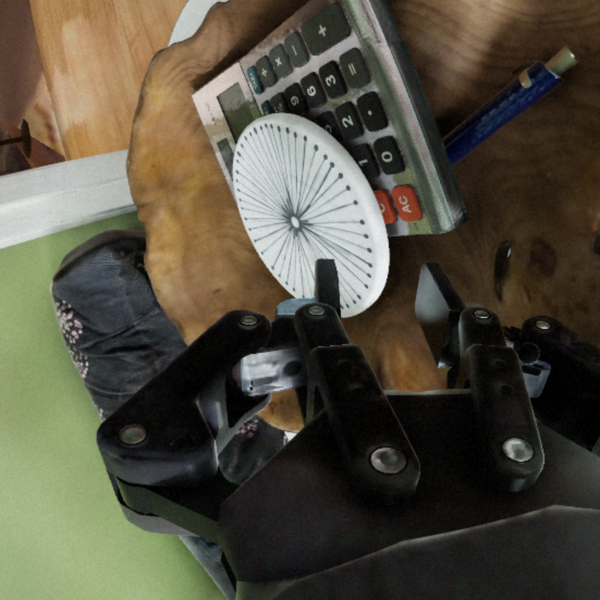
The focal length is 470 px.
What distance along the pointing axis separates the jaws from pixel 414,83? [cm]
about 1cm
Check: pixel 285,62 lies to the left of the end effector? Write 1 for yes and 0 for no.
1
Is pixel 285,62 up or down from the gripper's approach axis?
up
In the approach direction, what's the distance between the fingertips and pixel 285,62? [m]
about 0.05m
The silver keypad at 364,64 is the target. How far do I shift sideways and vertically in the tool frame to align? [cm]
1cm to the left, 8cm up
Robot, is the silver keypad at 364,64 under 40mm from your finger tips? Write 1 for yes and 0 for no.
0
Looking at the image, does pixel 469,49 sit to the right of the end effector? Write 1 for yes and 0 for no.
1
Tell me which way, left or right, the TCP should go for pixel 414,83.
right
